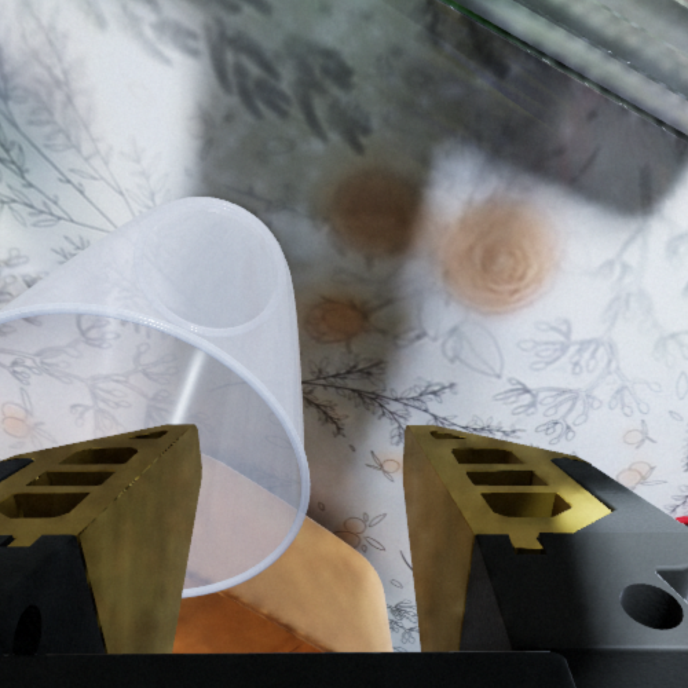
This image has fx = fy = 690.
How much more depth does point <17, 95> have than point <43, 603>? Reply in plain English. That's about 5.0 in.
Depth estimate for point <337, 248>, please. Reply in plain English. 8.6 in.
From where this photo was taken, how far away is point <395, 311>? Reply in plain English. I'd estimate 9.0 in.
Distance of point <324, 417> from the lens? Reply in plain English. It's 10.0 in away.
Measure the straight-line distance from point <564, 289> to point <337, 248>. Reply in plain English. Roughly 2.9 in in a straight line.
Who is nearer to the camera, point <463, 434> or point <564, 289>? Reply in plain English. Pretty sure it's point <463, 434>.
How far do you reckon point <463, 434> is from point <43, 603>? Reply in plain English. Roughly 3.1 in in a straight line.
